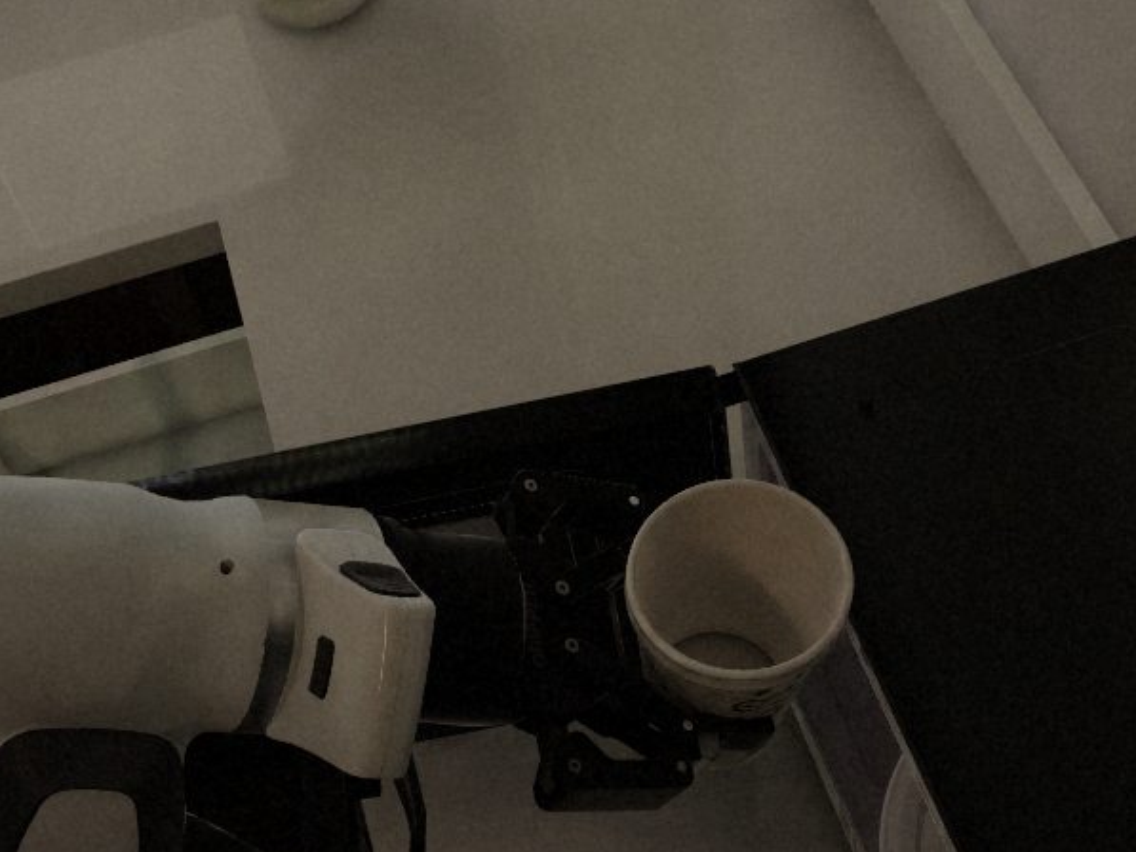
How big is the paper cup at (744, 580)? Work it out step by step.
Physical span ≈ 8.8 cm
Edge pixels: (626, 580), (854, 580)
Apparent span = 854 − 626 = 228 px
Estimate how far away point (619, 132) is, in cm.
148.3
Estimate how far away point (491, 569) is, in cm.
66.1
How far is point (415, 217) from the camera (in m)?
1.46
